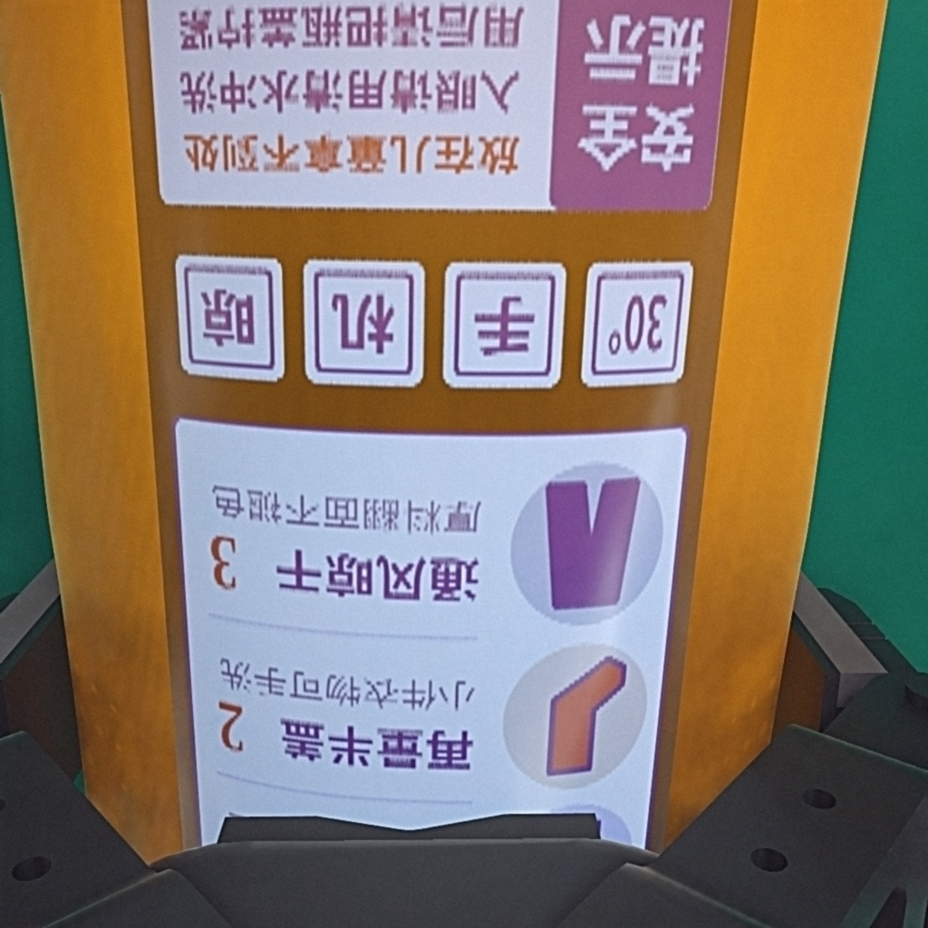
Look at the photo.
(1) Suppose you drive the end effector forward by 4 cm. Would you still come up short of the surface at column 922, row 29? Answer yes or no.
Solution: no
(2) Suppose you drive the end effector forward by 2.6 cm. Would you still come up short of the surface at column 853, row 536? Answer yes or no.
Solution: no
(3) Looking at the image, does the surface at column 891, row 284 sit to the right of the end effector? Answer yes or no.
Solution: yes
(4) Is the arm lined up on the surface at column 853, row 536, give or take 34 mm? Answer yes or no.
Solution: no
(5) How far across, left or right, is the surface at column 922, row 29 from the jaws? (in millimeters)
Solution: right by 70 mm
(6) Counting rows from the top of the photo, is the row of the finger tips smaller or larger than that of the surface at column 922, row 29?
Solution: larger
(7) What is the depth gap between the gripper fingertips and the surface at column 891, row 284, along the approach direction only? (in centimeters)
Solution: 1.3 cm
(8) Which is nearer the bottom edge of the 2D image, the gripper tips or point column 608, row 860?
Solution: point column 608, row 860
